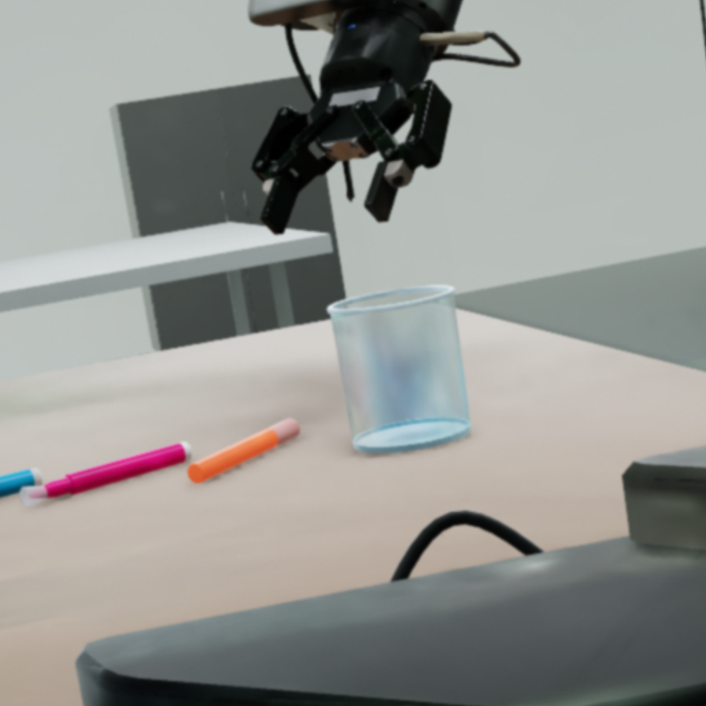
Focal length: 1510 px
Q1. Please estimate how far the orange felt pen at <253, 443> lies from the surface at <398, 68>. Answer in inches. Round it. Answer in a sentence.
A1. It's about 11 inches.

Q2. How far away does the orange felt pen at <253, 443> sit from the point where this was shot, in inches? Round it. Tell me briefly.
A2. 42 inches or so.

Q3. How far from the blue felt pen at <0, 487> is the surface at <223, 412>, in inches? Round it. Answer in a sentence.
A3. They're about 10 inches apart.

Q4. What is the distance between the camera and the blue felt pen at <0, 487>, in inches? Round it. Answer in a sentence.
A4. I'd estimate 42 inches.

